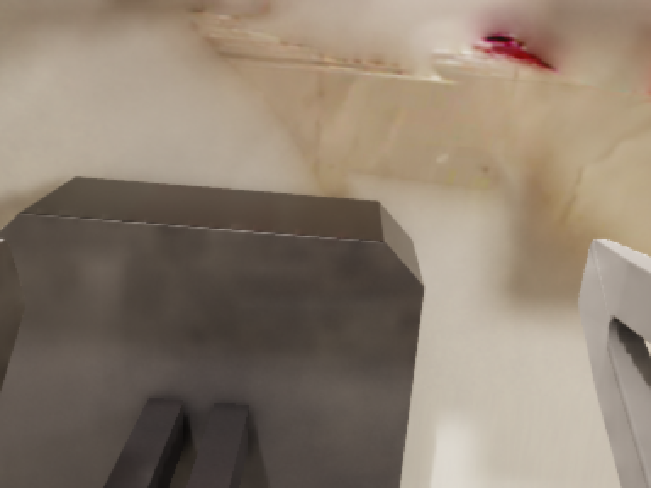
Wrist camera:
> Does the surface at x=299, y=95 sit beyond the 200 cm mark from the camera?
no
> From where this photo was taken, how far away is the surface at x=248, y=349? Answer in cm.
104 cm
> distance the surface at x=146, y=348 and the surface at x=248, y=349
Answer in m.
0.14 m
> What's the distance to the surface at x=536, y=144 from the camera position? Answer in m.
1.18 m
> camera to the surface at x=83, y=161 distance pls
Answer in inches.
48 in
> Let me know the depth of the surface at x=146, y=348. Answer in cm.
105 cm
